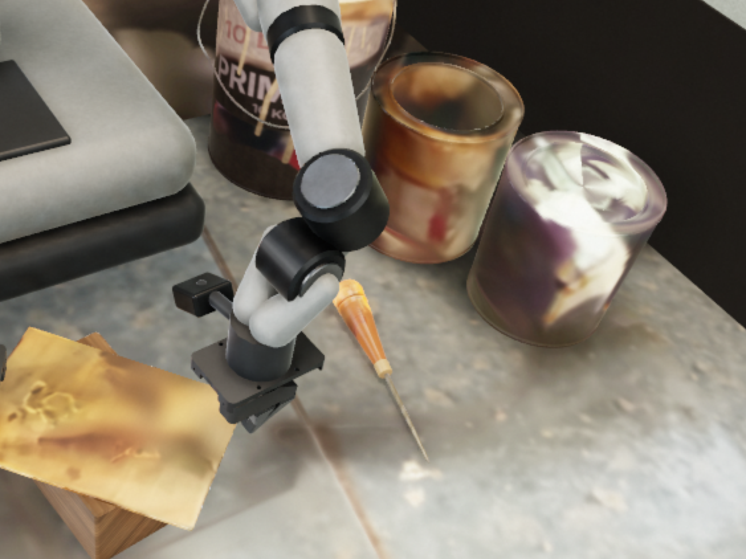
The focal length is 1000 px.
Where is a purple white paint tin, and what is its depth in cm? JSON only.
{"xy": [550, 239], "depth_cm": 105.1}
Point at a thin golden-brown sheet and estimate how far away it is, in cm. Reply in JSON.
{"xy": [68, 407], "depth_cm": 91.6}
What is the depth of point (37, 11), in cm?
113.9
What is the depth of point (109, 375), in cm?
94.6
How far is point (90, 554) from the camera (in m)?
0.910
